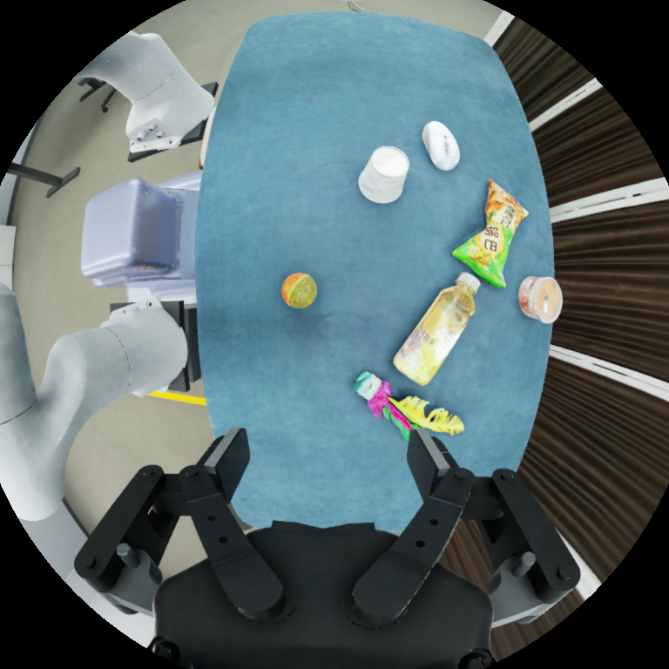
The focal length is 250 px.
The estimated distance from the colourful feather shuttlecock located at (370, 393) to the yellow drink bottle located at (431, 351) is 115 mm.
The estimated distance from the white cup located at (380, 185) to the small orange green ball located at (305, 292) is 193 mm.
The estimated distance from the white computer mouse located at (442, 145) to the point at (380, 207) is 169 mm.
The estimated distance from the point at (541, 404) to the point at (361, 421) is 840 mm.
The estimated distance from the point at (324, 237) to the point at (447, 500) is 384 mm.
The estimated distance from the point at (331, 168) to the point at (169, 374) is 451 mm.
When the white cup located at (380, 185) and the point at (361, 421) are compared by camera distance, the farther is the point at (361, 421).
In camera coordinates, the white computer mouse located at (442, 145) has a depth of 322 mm.
